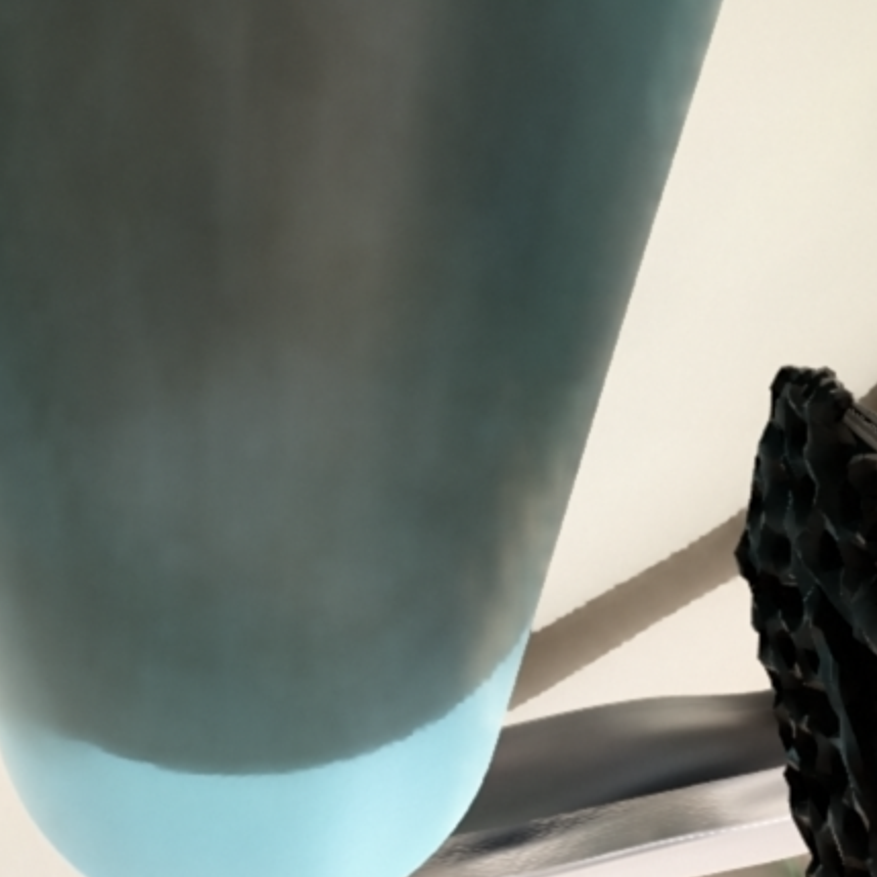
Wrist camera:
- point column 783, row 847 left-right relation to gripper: right
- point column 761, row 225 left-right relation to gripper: right
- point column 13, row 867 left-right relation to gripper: left
